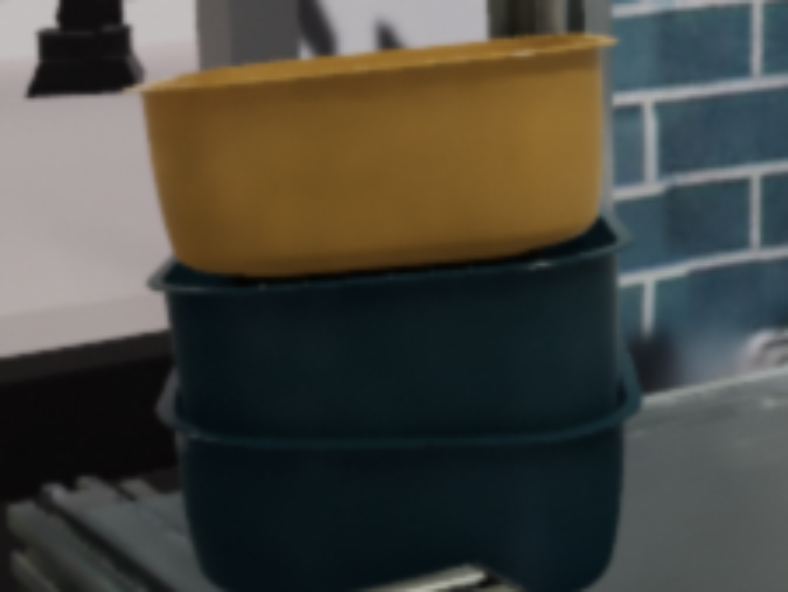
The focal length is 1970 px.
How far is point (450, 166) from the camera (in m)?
0.614
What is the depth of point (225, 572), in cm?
65.8
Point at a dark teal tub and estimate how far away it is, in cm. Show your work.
Pixel: (292, 341)
Edge pixels: (175, 365), (619, 311)
Size in the image = sqrt((619 - 175)^2 + (365 - 311)^2) = 447 px
Real size: about 14.6 cm
Distance from the camera = focal length * real size / size in the image = 1970 * 14.6 / 447 = 64.3 cm
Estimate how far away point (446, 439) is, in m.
0.623
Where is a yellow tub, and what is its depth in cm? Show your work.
Pixel: (365, 138)
Edge pixels: (154, 182), (602, 137)
Size in the image = sqrt((602 - 154)^2 + (182 - 137)^2) = 450 px
Real size: about 14.5 cm
Distance from the camera = focal length * real size / size in the image = 1970 * 14.5 / 450 = 63.5 cm
